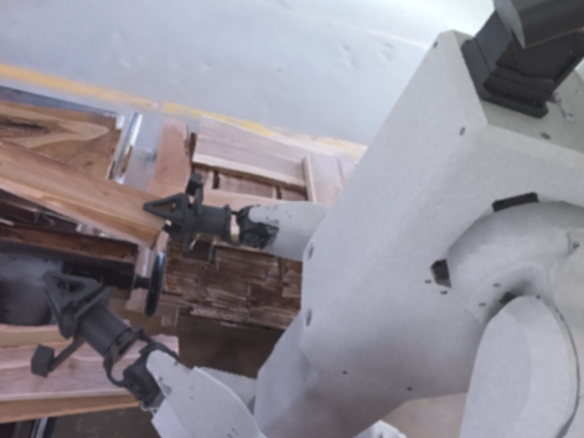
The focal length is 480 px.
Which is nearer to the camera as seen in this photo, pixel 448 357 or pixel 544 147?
pixel 544 147

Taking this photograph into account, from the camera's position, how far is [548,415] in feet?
1.28

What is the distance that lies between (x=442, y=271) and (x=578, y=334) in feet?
0.57

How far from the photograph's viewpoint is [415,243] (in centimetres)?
52.1

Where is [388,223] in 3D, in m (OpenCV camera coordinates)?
(0.100, 0.004, 0.528)

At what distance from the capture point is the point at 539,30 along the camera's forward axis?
1.157 ft

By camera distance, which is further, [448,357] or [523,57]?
[448,357]

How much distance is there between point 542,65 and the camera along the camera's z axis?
1.418ft

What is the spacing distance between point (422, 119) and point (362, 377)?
420mm

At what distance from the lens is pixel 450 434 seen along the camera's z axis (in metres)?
2.03

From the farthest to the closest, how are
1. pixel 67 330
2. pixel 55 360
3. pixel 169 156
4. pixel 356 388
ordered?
pixel 169 156
pixel 356 388
pixel 67 330
pixel 55 360

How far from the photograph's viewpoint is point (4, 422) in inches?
27.31

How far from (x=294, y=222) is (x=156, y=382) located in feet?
1.32

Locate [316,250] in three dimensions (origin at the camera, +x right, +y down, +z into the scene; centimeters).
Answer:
(3.5, 4.7, 75.3)

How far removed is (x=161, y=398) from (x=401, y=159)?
48.1 centimetres

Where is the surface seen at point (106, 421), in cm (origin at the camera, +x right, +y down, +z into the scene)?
(-62.6, 67.8, 158.3)

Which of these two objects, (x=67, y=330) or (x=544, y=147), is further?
(x=67, y=330)

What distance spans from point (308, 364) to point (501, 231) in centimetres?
46.6

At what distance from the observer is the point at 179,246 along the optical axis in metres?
1.53

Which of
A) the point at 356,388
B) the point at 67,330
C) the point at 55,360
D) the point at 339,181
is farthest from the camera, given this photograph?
the point at 339,181

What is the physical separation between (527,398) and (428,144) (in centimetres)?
23.2

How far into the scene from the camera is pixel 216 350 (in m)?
1.88

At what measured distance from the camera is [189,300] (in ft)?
5.47
